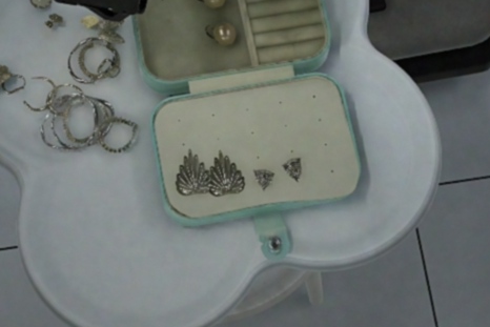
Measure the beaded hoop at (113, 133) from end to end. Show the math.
True span ~ 3.1 cm
Endpoints: (97, 130), (135, 139)
Apparent span = sqrt((135 - 97)**2 + (139 - 130)**2) = 39 px
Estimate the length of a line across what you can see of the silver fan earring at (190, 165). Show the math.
True span ~ 3.8 cm
Endpoints: (189, 148), (194, 194)
Apparent span = sqrt((194 - 189)**2 + (194 - 148)**2) = 46 px
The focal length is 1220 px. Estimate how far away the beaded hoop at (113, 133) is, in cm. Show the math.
Distance = focal length * true span / apparent span = 1220 * 3.1 / 39 = 97.0 cm
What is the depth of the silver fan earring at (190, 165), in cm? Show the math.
Distance = focal length * true span / apparent span = 1220 * 3.8 / 46 = 100.8 cm
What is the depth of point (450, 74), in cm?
144.1
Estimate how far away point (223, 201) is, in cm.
95.0
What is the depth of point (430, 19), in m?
1.345
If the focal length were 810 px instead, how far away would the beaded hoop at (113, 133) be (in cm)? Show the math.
Distance = focal length * true span / apparent span = 810 * 3.1 / 39 = 64.4 cm
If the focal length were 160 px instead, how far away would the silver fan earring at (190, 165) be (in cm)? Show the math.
Distance = focal length * true span / apparent span = 160 * 3.8 / 46 = 13.2 cm
